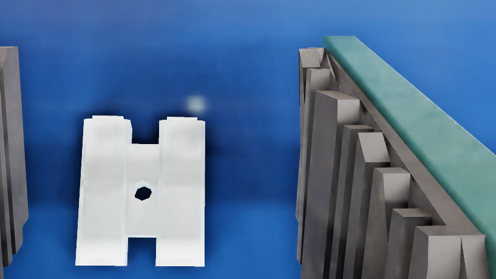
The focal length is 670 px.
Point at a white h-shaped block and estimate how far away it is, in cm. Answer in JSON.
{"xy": [164, 174], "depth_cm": 9.4}
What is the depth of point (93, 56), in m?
0.11
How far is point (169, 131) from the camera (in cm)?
9.6
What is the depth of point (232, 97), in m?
0.11
